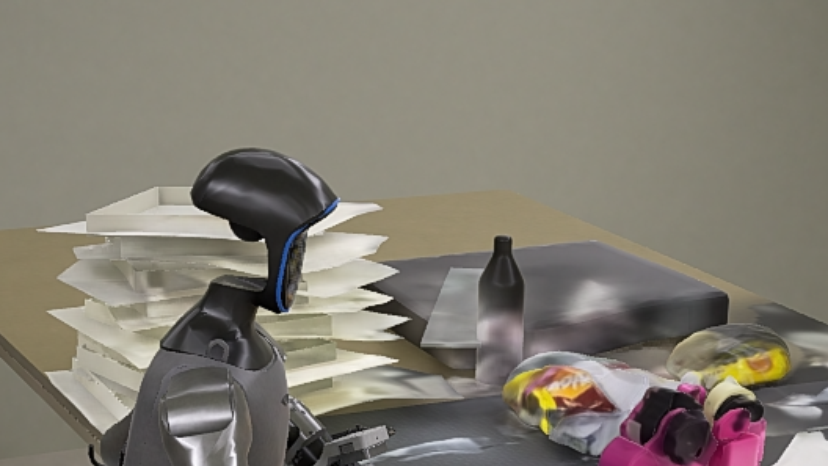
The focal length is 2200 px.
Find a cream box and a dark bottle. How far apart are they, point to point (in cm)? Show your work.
Cream box: pixel (177, 207), depth ≈ 304.3 cm
Dark bottle: pixel (497, 336), depth ≈ 309.2 cm
Difference in the image plane ≈ 47.9 cm
Depth difference = 309.2 - 304.3 = 4.9 cm
Distance = sqrt(difference in the image plane^2 + depth difference^2) = sqrt(47.9^2 + 4.9^2) = 48.1 cm
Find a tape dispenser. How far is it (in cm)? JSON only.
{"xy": [684, 433], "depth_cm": 263.4}
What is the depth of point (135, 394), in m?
2.907
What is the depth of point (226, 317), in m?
2.121
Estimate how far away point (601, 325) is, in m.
3.262
